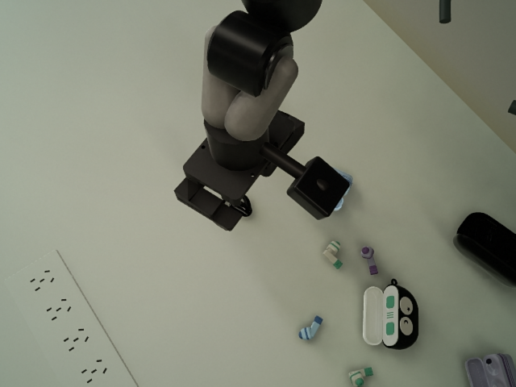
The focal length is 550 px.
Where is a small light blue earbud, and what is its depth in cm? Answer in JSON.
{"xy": [315, 324], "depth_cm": 62.8}
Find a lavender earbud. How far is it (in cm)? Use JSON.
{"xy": [368, 253], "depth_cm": 65.8}
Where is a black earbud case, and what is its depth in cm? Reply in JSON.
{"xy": [498, 254], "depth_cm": 66.8}
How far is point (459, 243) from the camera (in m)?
0.62
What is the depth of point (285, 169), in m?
0.49
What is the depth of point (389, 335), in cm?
60.9
